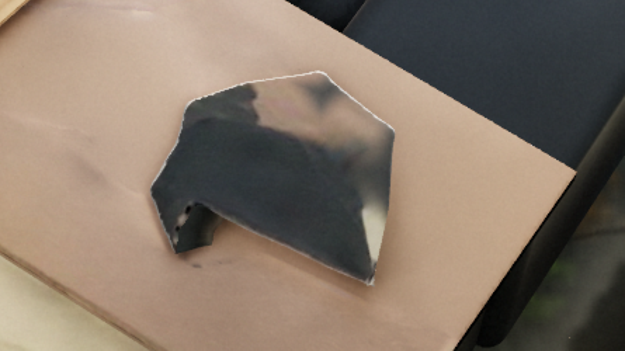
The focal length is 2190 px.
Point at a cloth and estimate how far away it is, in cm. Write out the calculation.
Location: (253, 171)
Edges: (171, 150), (390, 185)
Size in pixels = sqrt((390 - 171)**2 + (185 - 150)**2) = 222 px
Actual size ~ 23.3 cm
Depth = focal length * actual size / size in pixels = 2190 * 23.3 / 222 = 229.9 cm
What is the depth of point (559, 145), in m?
2.841
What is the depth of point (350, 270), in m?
2.164
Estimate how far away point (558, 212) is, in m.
2.912
